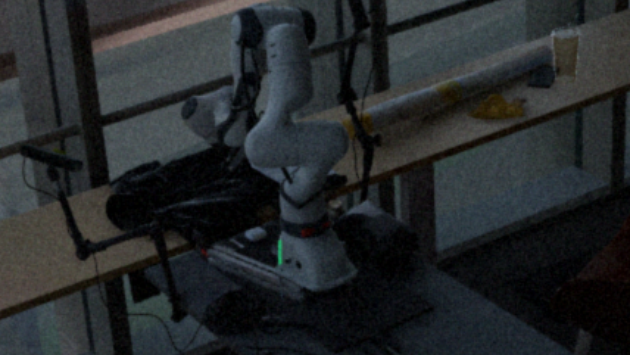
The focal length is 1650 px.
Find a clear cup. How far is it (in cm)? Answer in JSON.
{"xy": [570, 36], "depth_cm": 510.6}
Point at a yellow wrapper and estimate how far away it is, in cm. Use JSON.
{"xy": [493, 106], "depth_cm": 500.8}
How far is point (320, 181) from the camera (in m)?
4.076
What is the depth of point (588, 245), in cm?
573.7
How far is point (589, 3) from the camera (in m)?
5.822
